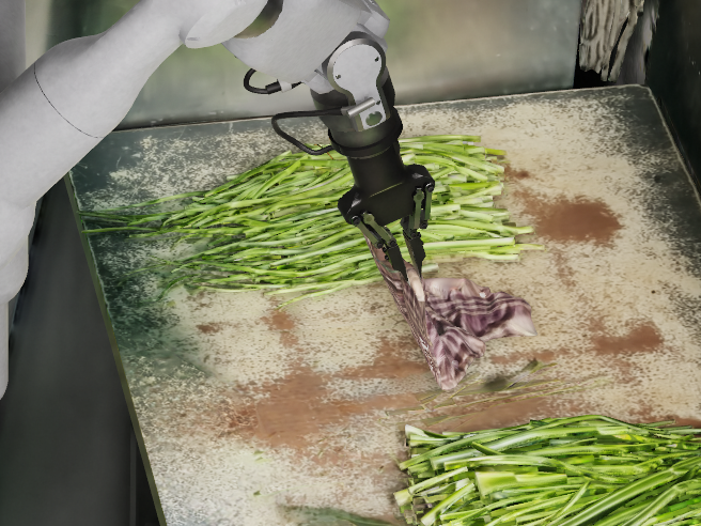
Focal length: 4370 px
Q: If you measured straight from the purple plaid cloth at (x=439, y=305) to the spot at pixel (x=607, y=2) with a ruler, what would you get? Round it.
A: 0.5m
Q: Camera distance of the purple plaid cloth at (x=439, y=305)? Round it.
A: 4.4m
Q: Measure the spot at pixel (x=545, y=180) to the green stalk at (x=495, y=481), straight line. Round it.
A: 0.6m
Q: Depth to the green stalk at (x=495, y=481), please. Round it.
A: 4.1m
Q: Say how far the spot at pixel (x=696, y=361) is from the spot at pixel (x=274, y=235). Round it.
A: 0.5m
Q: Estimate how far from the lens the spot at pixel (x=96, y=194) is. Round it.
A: 4.5m
